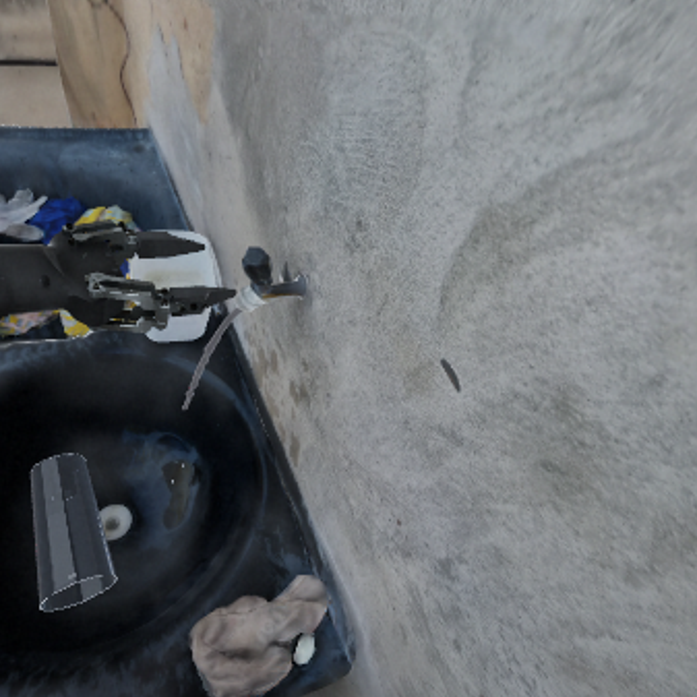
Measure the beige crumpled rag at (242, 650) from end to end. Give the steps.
Actual size ~ 14.9 cm
Edge pixels: (196, 668), (320, 621)
Size in pixels = sqrt((320 - 196)**2 + (668 - 621)**2) = 133 px
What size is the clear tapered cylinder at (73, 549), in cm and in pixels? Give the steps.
Actual size ~ 22.2 cm
Edge pixels: (66, 453), (78, 603)
Size in pixels = sqrt((78 - 66)**2 + (603 - 453)**2) = 150 px
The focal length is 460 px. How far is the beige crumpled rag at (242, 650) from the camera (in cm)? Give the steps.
Distance from the camera = focal length * actual size / size in pixels = 460 * 14.9 / 133 = 51.5 cm
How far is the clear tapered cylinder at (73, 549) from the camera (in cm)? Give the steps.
Distance from the camera = focal length * actual size / size in pixels = 460 * 22.2 / 150 = 68.1 cm
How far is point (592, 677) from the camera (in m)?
0.25
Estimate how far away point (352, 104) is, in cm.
34.6
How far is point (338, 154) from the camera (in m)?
0.38
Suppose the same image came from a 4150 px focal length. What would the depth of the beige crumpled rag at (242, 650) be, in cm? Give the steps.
Distance from the camera = focal length * actual size / size in pixels = 4150 * 14.9 / 133 = 464.9 cm
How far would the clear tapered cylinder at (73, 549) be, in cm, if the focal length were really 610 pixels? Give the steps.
Distance from the camera = focal length * actual size / size in pixels = 610 * 22.2 / 150 = 90.3 cm
